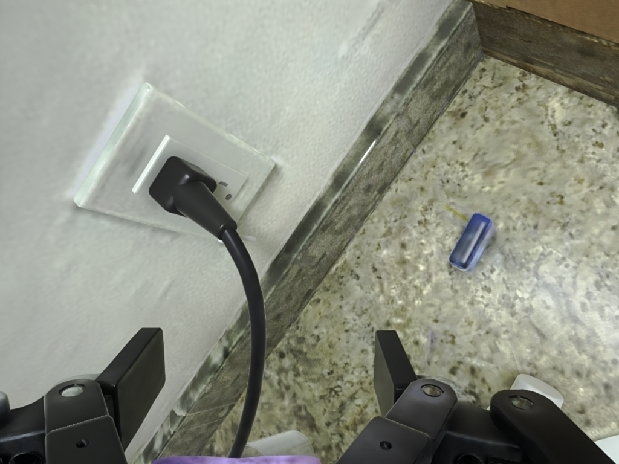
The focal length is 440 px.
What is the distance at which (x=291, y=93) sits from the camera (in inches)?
10.54

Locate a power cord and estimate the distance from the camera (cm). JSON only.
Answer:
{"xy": [259, 344], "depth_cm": 22.0}

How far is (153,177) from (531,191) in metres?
0.291

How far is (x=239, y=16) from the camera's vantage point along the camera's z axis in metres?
0.212

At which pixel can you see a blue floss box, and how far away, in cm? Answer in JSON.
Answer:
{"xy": [462, 257], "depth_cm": 33.1}

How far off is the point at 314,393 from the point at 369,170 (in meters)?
0.211

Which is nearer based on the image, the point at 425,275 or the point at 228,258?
the point at 228,258

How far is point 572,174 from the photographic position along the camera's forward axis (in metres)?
0.343

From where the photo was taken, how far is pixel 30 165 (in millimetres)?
182

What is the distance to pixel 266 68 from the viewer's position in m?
0.242

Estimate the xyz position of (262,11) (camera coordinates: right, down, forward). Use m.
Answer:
(-0.023, -0.111, 0.219)

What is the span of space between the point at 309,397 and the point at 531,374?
7.51 inches

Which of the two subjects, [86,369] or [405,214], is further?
[405,214]

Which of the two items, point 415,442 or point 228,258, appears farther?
point 228,258

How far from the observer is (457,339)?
359mm

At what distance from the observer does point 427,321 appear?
14.69 inches

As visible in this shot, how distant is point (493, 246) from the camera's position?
36.0 centimetres

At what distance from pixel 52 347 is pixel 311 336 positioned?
23.0 centimetres

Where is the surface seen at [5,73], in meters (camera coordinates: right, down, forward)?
(-0.109, -0.057, 0.158)
